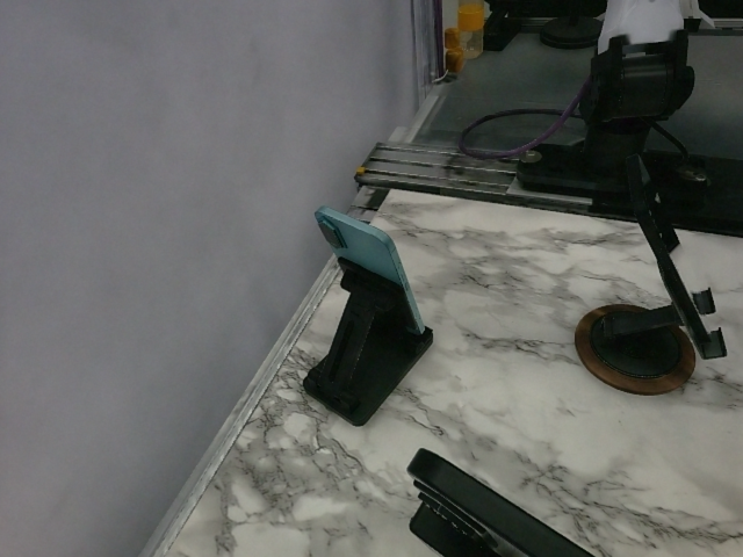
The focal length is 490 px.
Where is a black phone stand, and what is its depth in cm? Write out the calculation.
Position in the image: (635, 337)
Edges: (620, 304), (681, 386)
Span in pixels = sqrt((681 - 620)^2 + (386 - 304)^2) = 102 px
Actual span ≈ 8.8 cm
Distance = focal length * actual span / span in pixels = 490 * 8.8 / 102 = 42.3 cm
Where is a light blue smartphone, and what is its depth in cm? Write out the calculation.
Position in the image: (363, 250)
Edges: (321, 205), (415, 300)
Span in pixels = sqrt((415 - 321)^2 + (300 - 205)^2) = 134 px
Actual span ≈ 10.6 cm
Distance = focal length * actual span / span in pixels = 490 * 10.6 / 134 = 38.8 cm
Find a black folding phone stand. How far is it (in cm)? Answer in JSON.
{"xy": [361, 345], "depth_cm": 40.0}
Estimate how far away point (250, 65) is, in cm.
42.4
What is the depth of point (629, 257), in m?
0.509
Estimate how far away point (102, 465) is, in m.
0.350
